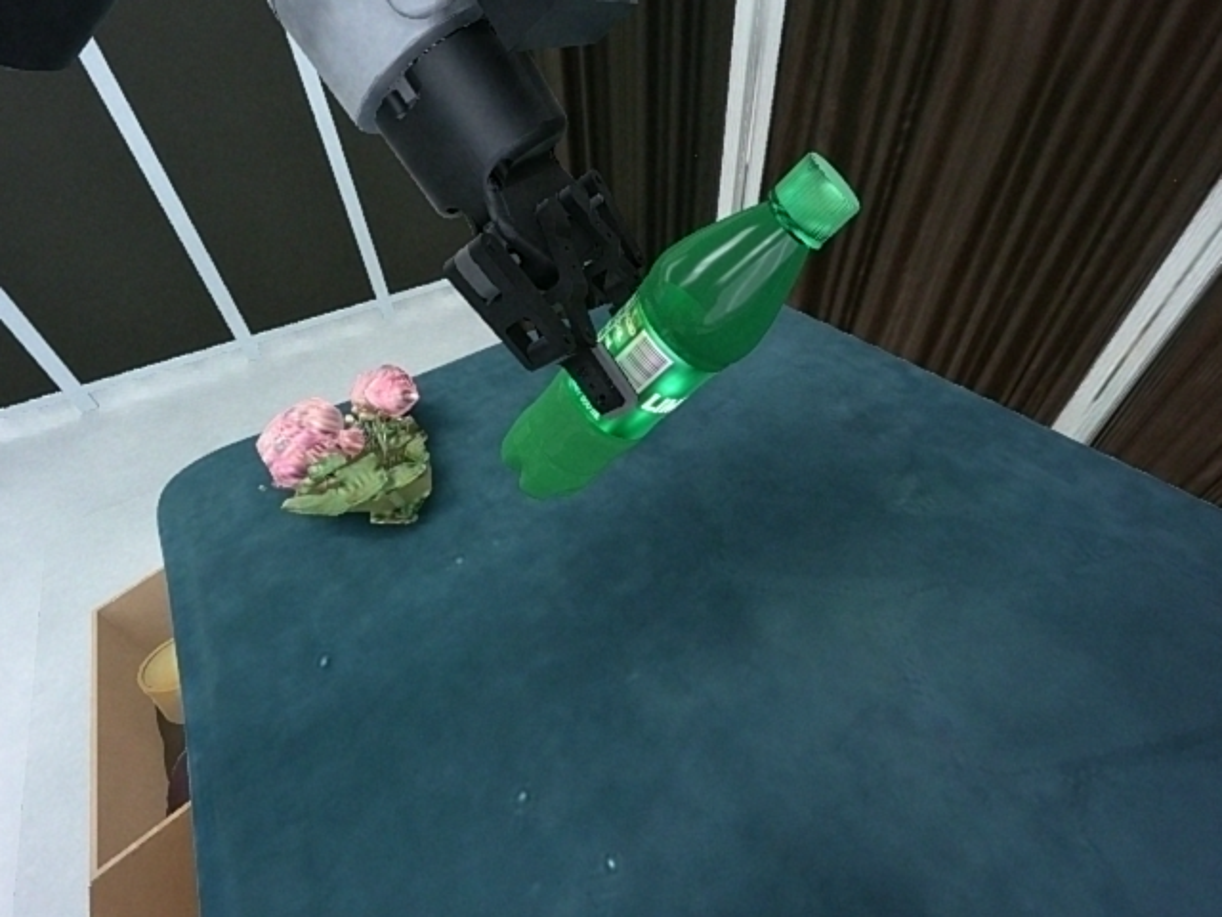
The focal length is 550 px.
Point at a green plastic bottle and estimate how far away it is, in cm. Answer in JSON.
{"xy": [701, 274], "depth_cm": 23.6}
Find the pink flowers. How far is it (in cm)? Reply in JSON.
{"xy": [358, 480], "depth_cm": 43.2}
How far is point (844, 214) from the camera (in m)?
0.217
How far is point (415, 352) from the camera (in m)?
2.082
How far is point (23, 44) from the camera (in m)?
0.163
